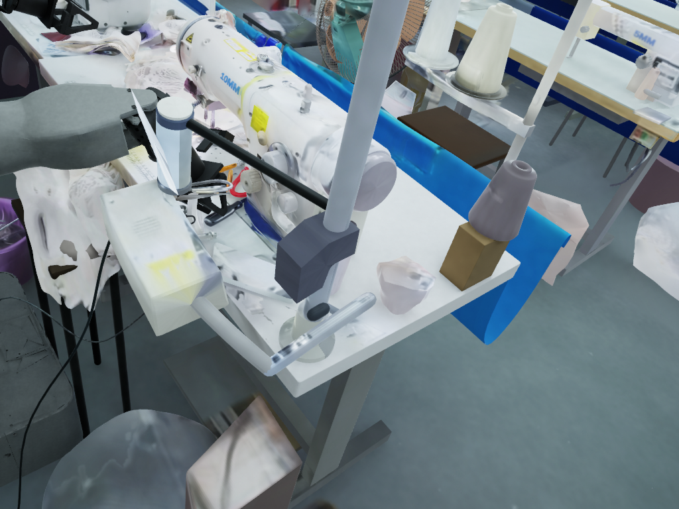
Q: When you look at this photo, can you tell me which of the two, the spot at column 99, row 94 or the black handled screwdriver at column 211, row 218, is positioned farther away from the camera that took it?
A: black handled screwdriver at column 211, row 218
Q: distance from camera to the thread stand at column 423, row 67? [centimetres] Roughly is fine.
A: 100
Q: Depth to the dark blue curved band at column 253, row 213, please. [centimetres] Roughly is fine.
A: 99
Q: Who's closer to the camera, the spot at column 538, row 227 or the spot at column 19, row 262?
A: spot at column 538, row 227
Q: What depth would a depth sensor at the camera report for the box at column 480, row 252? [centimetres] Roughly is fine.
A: 90
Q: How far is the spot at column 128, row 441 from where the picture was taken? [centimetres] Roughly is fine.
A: 118
